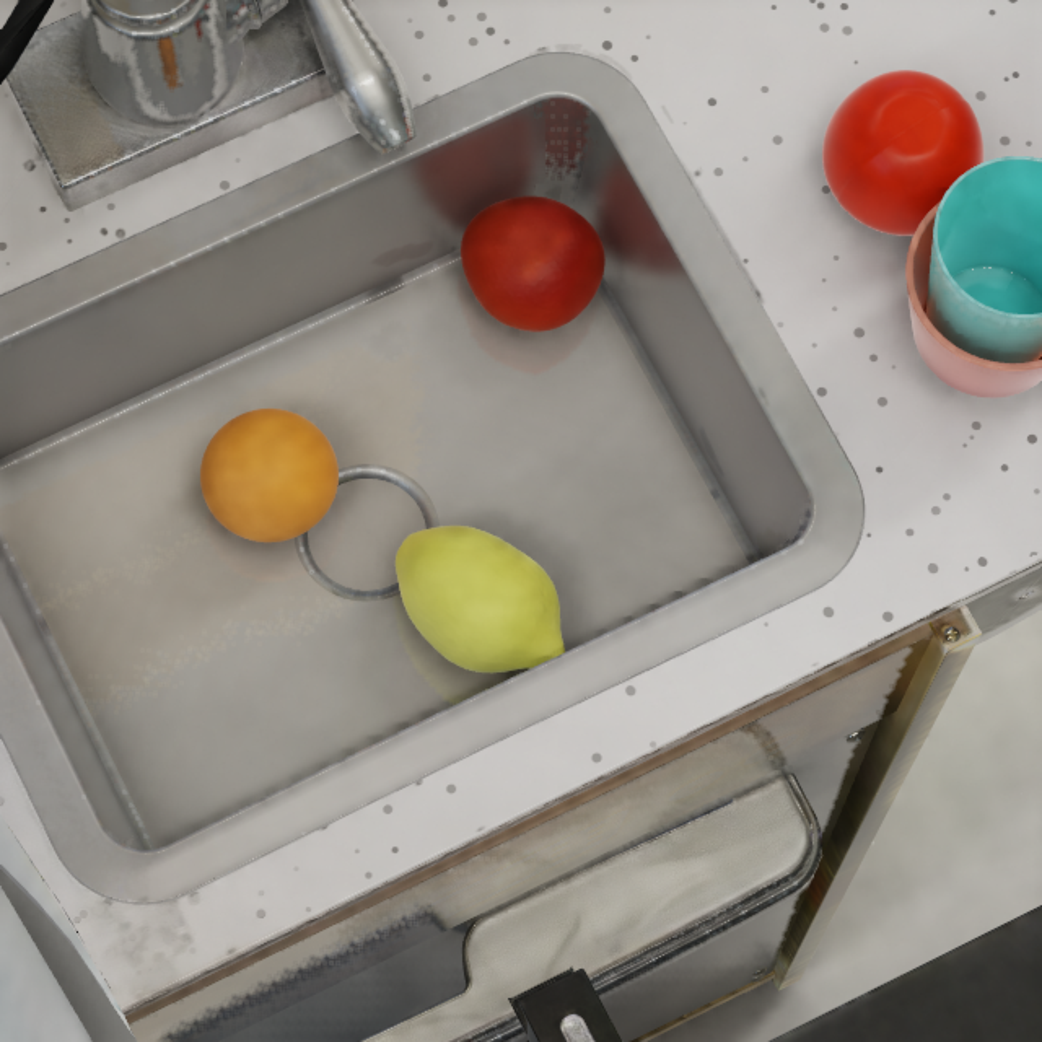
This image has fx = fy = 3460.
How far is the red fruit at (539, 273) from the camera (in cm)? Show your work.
Real span ≈ 4.3 cm
Endpoints: (503, 200), (565, 323)
Apparent span = √((565 - 503)² + (323 - 200)²) = 138 px
Distance = focal length · real span / apparent span = 3460 · 4.3 / 138 = 107.8 cm
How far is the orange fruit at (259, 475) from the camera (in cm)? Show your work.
Real span ≈ 4.1 cm
Endpoints: (200, 475), (338, 475)
Apparent span = 338 - 200 = 138 px
Distance = focal length · real span / apparent span = 3460 · 4.1 / 138 = 102.8 cm
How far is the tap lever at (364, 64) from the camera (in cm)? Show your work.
Real span ≈ 2.0 cm
Endpoints: (328, 83), (388, 53)
Apparent span = √((388 - 328)² + (83 - 53)²) = 67 px
Distance = focal length · real span / apparent span = 3460 · 2.0 / 67 = 103.3 cm
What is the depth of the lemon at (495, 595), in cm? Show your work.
Real span ≈ 4.5 cm
Endpoints: (405, 608), (555, 588)
Apparent span = √((555 - 405)² + (608 - 588)²) = 151 px
Distance = focal length · real span / apparent span = 3460 · 4.5 / 151 = 103.1 cm
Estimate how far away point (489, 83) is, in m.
1.041
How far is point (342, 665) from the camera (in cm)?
105.3
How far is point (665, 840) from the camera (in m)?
1.101
